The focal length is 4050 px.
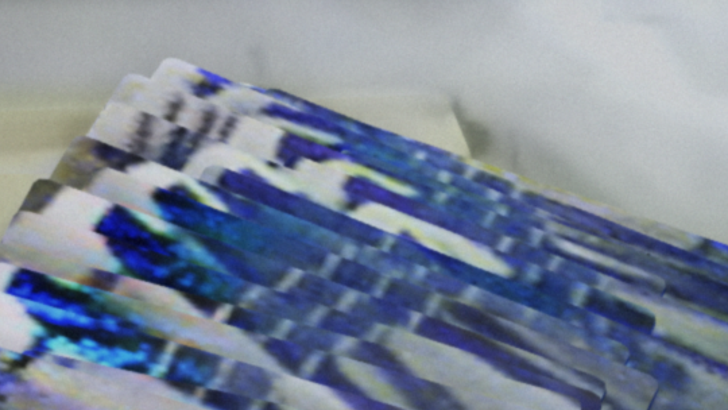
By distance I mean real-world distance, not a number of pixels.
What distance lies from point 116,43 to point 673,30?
0.165 metres

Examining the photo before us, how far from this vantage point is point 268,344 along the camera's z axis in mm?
1038

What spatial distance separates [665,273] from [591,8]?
144mm

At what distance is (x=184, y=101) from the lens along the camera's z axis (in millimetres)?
1118

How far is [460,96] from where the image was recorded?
1168 millimetres

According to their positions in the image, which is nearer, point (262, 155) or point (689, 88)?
point (262, 155)

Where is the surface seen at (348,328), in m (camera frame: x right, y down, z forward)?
(-0.004, 0.032, 1.047)

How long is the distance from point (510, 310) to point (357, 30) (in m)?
0.158

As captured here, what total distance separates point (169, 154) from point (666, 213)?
0.470 feet

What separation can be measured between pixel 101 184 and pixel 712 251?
0.166 meters

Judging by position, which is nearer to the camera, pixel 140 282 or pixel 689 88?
pixel 140 282

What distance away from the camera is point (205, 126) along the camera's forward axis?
111.3cm

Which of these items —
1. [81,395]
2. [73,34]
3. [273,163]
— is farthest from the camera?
[73,34]

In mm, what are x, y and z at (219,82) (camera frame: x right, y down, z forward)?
(-40, -34, 1129)

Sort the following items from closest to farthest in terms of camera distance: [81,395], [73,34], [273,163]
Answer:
[81,395] → [273,163] → [73,34]

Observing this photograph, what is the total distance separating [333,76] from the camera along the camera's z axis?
117.1 centimetres

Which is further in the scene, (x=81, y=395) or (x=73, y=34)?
(x=73, y=34)

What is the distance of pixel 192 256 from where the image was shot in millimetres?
1064

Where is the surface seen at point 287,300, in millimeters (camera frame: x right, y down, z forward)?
(-20, 25, 1052)

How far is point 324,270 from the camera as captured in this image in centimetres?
106.3

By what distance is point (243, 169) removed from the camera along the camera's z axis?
109.5 cm

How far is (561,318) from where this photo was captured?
1.059m

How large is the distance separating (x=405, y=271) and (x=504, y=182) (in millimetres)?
57
